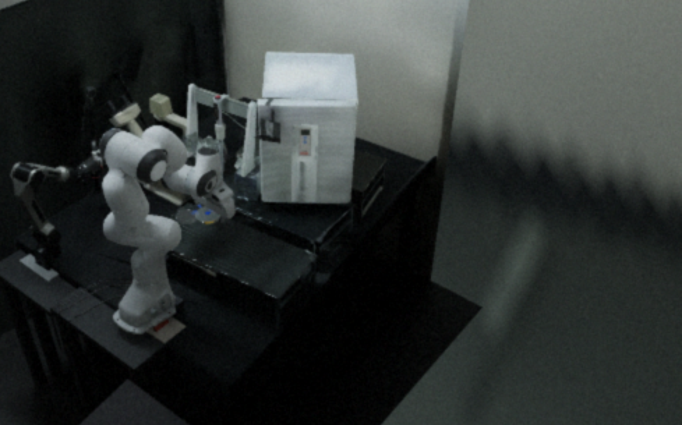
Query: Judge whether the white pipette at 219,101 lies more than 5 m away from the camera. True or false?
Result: False
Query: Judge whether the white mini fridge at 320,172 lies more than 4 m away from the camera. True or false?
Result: False
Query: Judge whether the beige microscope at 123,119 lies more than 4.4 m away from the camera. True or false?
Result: False
